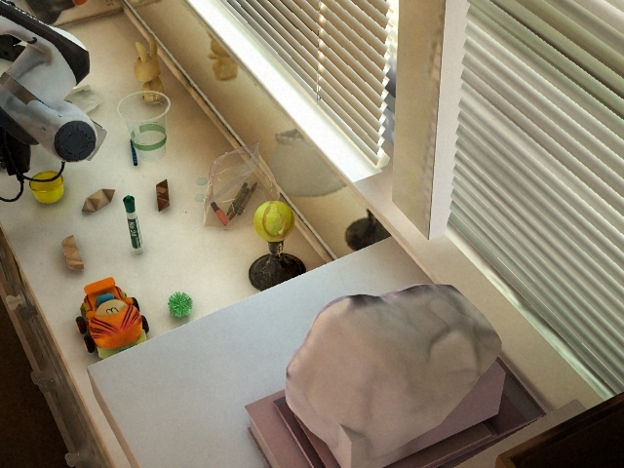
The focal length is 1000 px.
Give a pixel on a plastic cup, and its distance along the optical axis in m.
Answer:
[142, 133], 1.798 m

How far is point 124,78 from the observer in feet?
6.781

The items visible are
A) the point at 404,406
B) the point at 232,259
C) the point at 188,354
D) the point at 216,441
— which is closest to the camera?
the point at 404,406

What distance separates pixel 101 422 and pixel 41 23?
60.6 cm

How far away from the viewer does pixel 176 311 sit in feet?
5.066

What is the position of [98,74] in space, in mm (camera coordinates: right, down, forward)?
(-443, -331, 2080)

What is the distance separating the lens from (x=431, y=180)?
120.7 centimetres

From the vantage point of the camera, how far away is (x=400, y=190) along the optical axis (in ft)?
4.248

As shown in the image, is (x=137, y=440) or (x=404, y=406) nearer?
(x=404, y=406)

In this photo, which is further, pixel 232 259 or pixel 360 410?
pixel 232 259

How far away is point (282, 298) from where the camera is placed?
129.2 centimetres

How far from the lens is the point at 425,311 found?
40.05 inches

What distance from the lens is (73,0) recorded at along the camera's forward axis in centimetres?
227.6

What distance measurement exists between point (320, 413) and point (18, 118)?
2.672ft

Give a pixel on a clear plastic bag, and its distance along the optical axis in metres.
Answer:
[238,195], 1.682 metres

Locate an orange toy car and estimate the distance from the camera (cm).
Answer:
(112, 325), 148.6 cm

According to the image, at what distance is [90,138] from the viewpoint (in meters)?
1.593

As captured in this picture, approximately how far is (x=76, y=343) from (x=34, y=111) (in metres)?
0.368

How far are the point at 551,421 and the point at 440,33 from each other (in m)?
0.421

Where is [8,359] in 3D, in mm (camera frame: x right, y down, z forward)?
(-804, 332, 2648)
